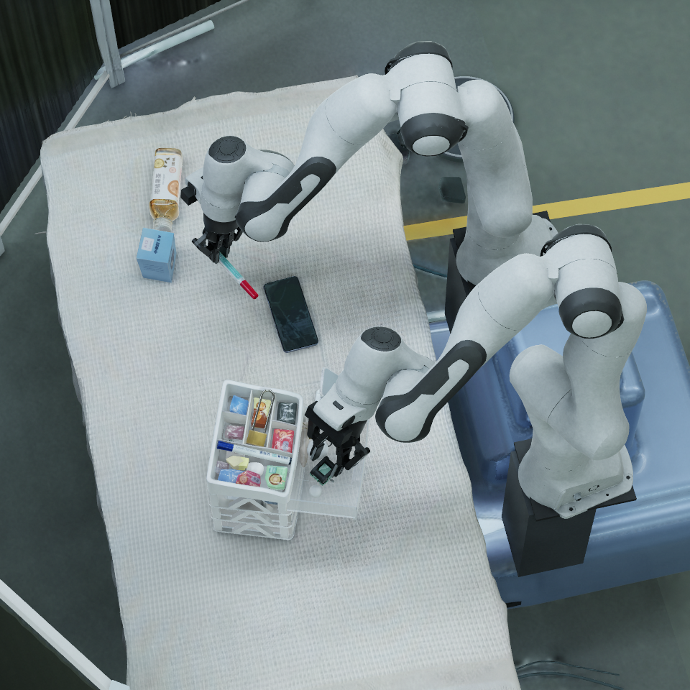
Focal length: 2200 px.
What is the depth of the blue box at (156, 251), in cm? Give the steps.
True size: about 10.8 cm
Edge pixels: (152, 279), (160, 230)
Size in pixels = sqrt((160 - 152)^2 + (279 - 230)^2) = 50 px
Depth = focal length * true size / size in pixels = 2200 * 10.8 / 50 = 475.2 cm
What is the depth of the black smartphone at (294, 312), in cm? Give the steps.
True size: about 7.4 cm
Edge pixels: (274, 319), (308, 308)
Size in pixels = sqrt((308 - 274)^2 + (319 - 308)^2) = 36 px
Depth = focal length * true size / size in pixels = 2200 * 7.4 / 36 = 452.2 cm
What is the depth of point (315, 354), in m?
4.466
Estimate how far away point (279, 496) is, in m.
4.093
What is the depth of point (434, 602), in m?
4.218
